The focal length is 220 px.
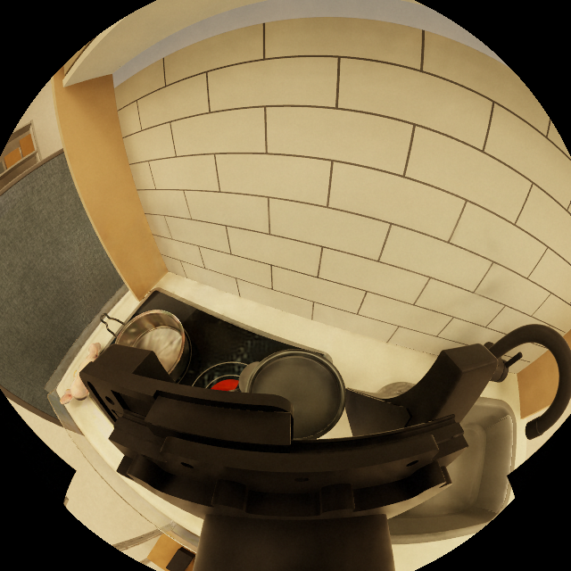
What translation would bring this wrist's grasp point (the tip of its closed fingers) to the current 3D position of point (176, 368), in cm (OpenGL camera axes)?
(-11.9, -0.3, -4.2)

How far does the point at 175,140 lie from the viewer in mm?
152

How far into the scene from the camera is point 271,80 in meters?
0.097

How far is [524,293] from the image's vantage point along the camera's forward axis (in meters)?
0.113

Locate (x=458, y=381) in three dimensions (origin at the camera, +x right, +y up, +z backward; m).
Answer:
(0.046, -0.026, -0.041)

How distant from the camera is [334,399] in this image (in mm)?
124

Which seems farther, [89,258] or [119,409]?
[89,258]

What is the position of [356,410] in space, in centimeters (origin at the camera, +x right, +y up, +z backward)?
(4.4, -7.8, -11.3)

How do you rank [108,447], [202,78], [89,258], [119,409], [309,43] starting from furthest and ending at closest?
[89,258] > [108,447] > [202,78] > [309,43] > [119,409]

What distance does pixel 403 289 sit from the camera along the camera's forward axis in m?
0.177

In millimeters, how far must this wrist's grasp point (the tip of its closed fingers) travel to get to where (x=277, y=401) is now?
124

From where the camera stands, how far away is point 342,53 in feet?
0.231

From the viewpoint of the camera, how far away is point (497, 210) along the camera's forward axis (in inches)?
3.65

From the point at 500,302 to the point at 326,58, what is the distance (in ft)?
0.803

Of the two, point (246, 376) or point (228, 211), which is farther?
point (228, 211)

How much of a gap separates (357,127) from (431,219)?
0.269 feet

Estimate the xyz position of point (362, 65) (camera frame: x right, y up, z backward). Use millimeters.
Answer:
(45, 129, -73)

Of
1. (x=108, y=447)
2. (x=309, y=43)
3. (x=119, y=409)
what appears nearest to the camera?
(x=119, y=409)

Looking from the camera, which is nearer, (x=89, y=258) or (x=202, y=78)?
(x=202, y=78)

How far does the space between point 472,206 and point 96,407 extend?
1.372 feet

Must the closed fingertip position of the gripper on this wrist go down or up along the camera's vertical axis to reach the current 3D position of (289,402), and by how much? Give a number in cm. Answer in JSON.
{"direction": "up", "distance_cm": 5.7}

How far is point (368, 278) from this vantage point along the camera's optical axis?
0.186 meters

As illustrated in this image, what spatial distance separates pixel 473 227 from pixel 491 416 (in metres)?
0.275

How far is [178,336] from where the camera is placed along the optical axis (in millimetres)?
236

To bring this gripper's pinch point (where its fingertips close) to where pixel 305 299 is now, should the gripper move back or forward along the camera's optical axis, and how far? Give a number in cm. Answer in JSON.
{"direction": "forward", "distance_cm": 9.2}

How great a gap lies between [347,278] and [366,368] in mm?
105

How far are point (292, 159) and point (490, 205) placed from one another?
0.487ft
